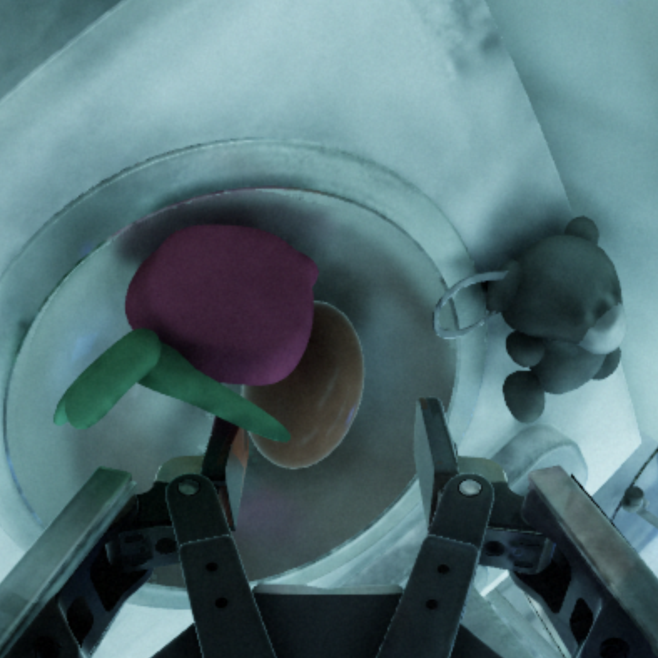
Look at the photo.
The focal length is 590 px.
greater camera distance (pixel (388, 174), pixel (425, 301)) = pixel (425, 301)
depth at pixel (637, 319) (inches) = 8.3
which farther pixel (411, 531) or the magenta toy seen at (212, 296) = pixel (411, 531)
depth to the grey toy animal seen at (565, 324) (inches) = 6.6
